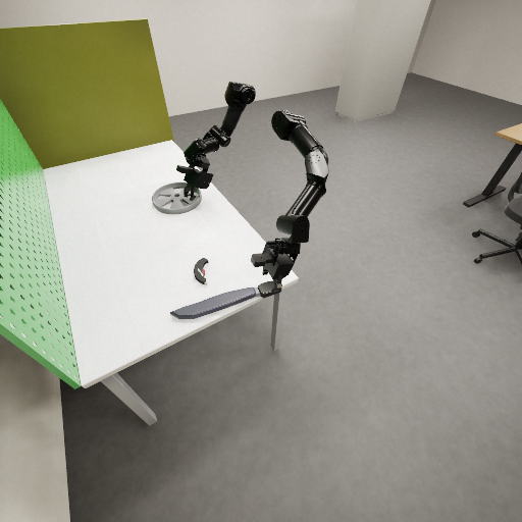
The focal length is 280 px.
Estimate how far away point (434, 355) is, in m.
1.803
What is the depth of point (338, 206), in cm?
289.6
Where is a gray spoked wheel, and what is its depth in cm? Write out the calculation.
Pixel: (171, 187)
Edge pixels: (152, 198), (201, 198)
Span in pixels = 201 − 152 = 49 px
True span ≈ 29.9 cm
Distance = focal length × true span ÷ span in pixels = 280 × 29.9 ÷ 49 = 170.9 cm
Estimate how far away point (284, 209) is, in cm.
285.3
